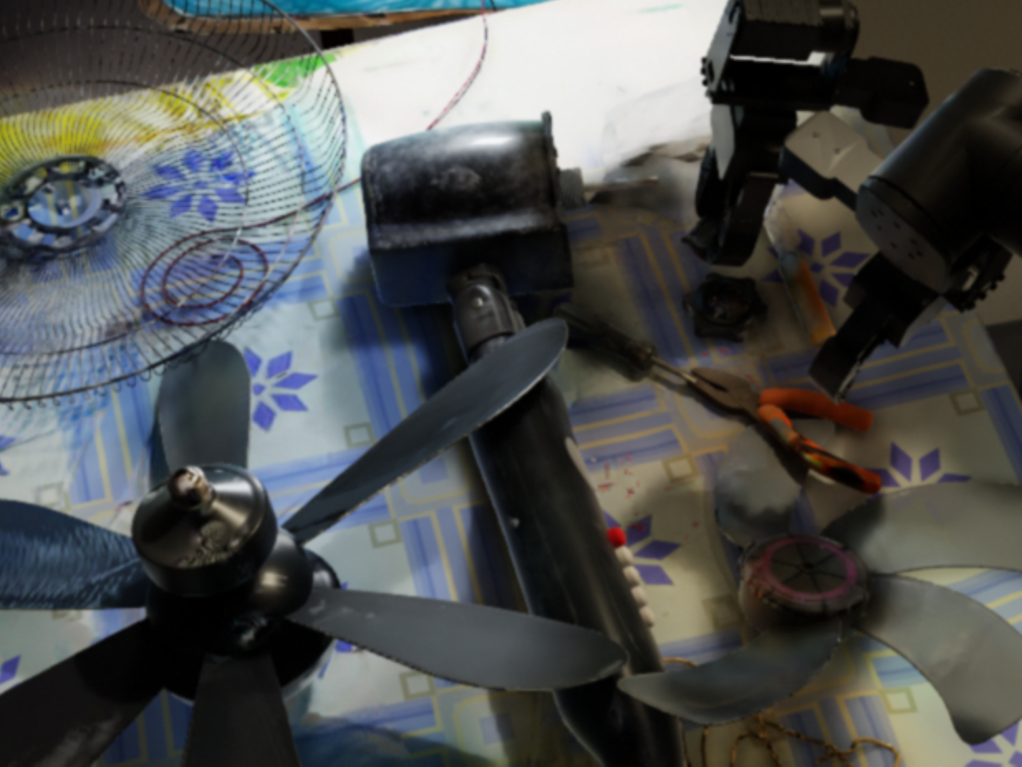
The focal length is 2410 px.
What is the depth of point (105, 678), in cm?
167.8
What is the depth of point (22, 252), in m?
2.038
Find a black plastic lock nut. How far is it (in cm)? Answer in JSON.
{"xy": [723, 328], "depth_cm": 196.2}
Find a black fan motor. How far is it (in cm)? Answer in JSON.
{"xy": [494, 179], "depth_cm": 192.7}
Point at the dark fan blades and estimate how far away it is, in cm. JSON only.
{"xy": [269, 615], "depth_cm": 167.7}
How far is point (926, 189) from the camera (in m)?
1.493
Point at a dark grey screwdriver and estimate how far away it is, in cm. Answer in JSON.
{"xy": [597, 337], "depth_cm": 195.0}
